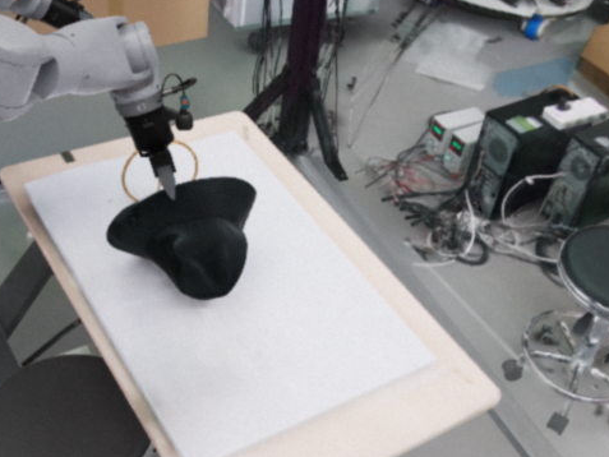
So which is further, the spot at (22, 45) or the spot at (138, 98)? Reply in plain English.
Farther: the spot at (138, 98)
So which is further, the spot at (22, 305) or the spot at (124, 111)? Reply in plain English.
Farther: the spot at (22, 305)
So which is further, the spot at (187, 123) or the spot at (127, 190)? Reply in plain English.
Farther: the spot at (127, 190)
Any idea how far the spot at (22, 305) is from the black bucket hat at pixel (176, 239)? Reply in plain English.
Best guess: 0.88 metres.
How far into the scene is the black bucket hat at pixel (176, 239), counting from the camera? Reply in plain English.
Approximately 1.55 metres.
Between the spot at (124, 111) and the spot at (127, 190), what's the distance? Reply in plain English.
Straight line: 0.41 metres.
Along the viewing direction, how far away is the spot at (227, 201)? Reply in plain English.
1.58 metres, roughly.
